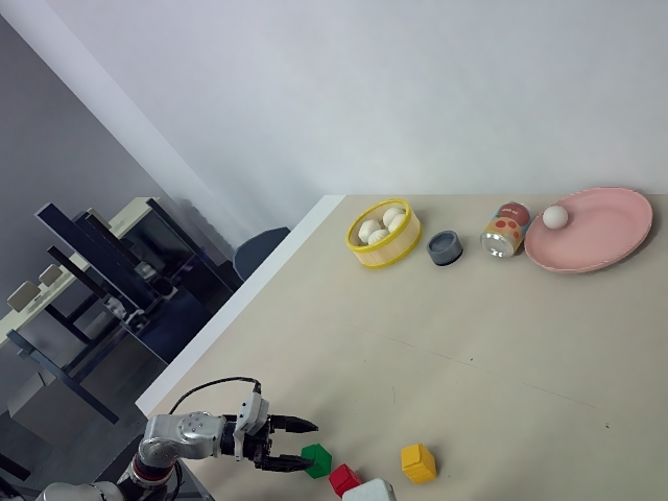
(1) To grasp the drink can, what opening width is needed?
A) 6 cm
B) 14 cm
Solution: A
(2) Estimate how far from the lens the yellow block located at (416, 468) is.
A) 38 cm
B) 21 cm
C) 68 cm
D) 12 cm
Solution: C
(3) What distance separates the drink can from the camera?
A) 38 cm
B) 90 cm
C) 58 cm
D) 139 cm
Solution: B
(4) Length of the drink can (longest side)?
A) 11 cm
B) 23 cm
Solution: A
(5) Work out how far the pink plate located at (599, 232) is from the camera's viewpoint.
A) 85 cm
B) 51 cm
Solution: A
